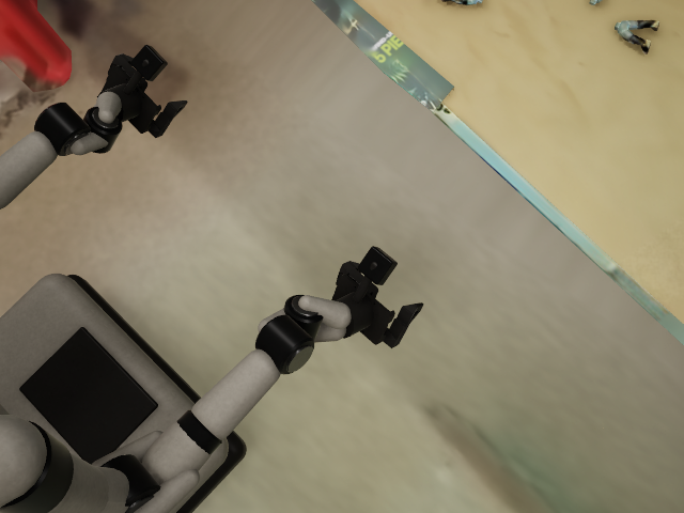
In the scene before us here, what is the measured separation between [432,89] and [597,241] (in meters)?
0.239

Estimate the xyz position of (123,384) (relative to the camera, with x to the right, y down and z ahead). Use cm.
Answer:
(-37.1, 21.7, 136.2)

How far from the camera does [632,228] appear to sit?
818mm

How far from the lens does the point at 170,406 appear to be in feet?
4.447

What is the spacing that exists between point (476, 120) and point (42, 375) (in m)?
0.906

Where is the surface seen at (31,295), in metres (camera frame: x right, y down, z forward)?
(-0.553, 0.069, 1.428)

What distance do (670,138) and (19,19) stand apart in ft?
4.144

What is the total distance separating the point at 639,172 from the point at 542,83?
0.460 feet

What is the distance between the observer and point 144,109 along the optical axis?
52.22 inches

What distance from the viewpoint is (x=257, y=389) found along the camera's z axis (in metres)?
1.061

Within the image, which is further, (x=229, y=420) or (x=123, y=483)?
(x=229, y=420)

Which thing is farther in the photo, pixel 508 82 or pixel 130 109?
pixel 130 109

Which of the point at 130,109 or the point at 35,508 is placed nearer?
the point at 35,508

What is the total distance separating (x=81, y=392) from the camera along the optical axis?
1.364m

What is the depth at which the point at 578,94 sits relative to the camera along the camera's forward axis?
862 millimetres

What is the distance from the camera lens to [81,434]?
1.344 metres

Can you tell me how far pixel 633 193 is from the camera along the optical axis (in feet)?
2.716
